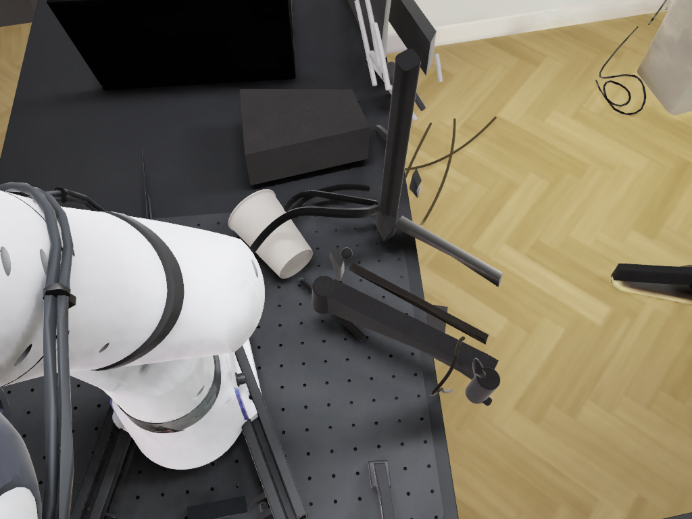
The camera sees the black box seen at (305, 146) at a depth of 99 centimetres.
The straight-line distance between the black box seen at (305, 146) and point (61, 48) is 56 centimetres.
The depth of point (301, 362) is 90 centimetres.
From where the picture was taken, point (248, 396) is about 83 centimetres away.
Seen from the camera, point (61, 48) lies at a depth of 121 centimetres.
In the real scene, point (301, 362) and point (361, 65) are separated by 58 centimetres, point to point.
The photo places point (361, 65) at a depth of 119 centimetres.
